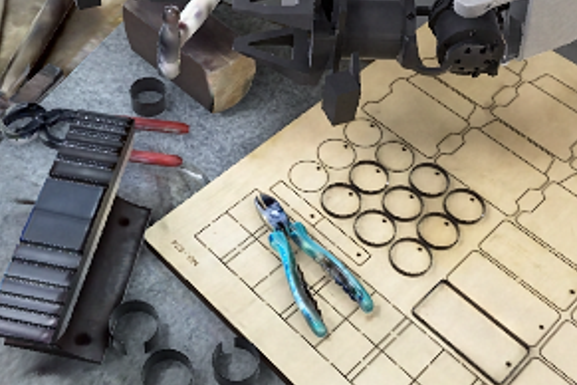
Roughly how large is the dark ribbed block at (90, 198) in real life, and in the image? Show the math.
Actual size: about 23.6 cm
Opposite edges: (39, 352), (118, 115)
Size in pixels = sqrt((118 - 39)^2 + (352 - 115)^2) = 250 px
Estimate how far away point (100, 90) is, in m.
0.945
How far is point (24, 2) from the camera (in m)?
1.071
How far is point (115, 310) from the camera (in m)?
0.746
